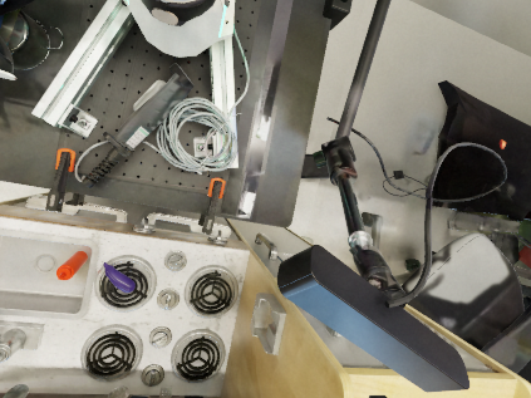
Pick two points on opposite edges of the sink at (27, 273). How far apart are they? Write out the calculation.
Physical size ≈ 18.7 cm
Edge pixels: (22, 316), (33, 232)
Size in the image = √((33 - 22)² + (316 - 232)²) = 85 px
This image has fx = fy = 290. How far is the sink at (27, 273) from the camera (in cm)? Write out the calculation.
Distance from the camera = focal length · physical size / size in the image = 290 · 18.7 / 85 = 63.8 cm
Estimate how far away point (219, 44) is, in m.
0.514
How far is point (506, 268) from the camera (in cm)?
96.3
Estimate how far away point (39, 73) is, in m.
0.499
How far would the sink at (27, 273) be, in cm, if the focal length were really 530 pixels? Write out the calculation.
Distance from the camera = focal length · physical size / size in the image = 530 · 18.7 / 85 = 116.6 cm
